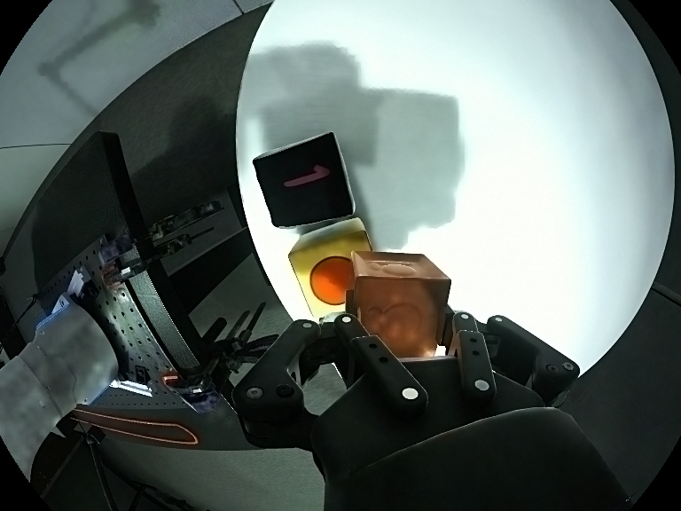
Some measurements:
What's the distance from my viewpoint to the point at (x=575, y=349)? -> 38.0 cm.
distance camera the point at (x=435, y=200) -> 30.1 cm.
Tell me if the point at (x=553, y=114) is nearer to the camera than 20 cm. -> No.
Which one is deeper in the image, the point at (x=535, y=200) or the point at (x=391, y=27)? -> The point at (x=535, y=200).
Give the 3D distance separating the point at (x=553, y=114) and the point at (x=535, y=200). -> 13.6 cm.
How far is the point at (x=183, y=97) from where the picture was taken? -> 86.8 cm.
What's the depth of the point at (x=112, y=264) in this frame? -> 27.1 cm.
